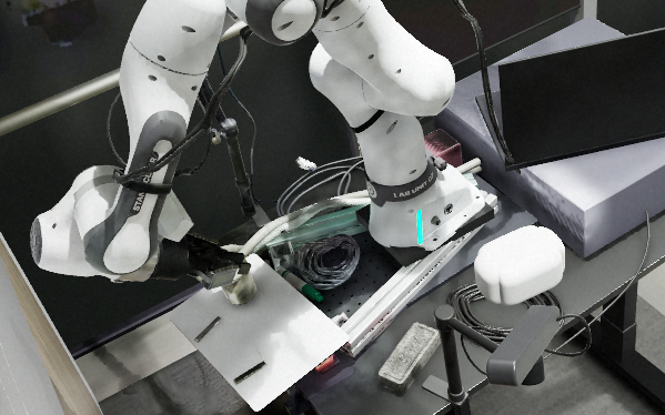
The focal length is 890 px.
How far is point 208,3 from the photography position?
112.6cm

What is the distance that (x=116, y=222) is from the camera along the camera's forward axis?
1.202 meters

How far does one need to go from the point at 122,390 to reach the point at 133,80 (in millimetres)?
1728

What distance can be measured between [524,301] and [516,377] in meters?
0.662

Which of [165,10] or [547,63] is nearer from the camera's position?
[165,10]

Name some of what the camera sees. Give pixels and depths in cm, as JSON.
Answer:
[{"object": "white case", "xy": [519, 269], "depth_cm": 148.6}, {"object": "grey rectangular block", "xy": [414, 344], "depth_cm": 150.3}, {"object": "grey cable coil", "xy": [326, 243], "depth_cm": 171.7}, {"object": "white board", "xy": [270, 341], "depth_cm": 153.2}, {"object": "laptop", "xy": [587, 84], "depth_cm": 153.0}]

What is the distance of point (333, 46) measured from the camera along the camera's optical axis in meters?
1.305

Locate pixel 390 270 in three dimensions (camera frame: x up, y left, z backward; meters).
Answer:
(-0.117, -0.108, -1.663)

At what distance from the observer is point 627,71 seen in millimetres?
1522

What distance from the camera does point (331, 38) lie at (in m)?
1.287

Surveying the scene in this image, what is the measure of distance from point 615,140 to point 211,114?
2.759 feet

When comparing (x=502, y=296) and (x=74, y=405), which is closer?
(x=502, y=296)

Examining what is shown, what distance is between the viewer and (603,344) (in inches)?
93.11

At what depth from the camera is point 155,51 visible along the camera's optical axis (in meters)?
1.139

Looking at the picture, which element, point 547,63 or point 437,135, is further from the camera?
point 437,135

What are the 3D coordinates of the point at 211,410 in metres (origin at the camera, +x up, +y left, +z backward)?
(-0.583, 0.348, -2.578)

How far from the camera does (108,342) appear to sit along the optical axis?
284.4 centimetres

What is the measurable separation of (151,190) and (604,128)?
84.8 centimetres
